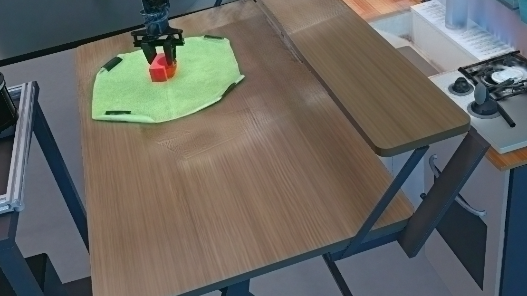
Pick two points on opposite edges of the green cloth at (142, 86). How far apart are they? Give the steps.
Real size ≈ 29.1 cm
Edge pixels: (92, 99), (237, 64)
Size in the image = sqrt((237 - 92)^2 + (99 - 64)^2) = 149 px
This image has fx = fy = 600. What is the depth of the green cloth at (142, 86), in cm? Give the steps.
Depth = focal length * real size / size in the image = 600 * 29.1 / 149 = 117.2 cm
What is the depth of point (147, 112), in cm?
109.8
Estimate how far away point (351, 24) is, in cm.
96.6
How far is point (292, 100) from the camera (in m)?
1.045
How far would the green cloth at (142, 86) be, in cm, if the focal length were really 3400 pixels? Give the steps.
Depth = focal length * real size / size in the image = 3400 * 29.1 / 149 = 664.0 cm
